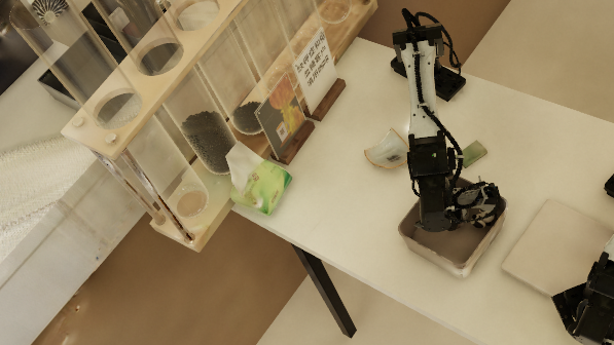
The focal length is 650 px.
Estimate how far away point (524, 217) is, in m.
1.413
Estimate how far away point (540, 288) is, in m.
1.308
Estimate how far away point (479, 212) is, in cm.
143.7
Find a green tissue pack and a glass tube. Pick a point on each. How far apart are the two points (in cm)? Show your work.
Green tissue pack: pixel (252, 183), depth ≈ 151.1 cm
Glass tube: pixel (76, 39), depth ≈ 105.7 cm
Gap in the image plane ≈ 30.1 cm
Depth gap = 151.1 - 105.7 = 45.4 cm
Total distance = √(gap in the image plane² + depth gap²) = √(30.1² + 45.4²) = 54.5 cm
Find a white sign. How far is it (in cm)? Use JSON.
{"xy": [315, 91], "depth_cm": 162.3}
